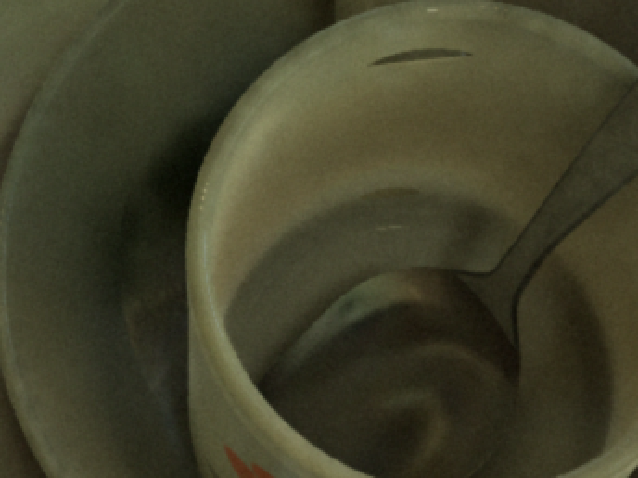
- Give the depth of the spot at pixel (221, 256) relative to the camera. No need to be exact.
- 0.43 m
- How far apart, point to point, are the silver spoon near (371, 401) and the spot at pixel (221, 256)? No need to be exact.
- 0.05 m
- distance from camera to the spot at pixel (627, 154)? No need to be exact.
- 0.40 m
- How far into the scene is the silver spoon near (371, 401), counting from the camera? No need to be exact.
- 0.46 m
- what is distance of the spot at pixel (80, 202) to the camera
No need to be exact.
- 0.47 m
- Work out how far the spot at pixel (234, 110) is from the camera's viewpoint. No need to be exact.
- 0.40 m
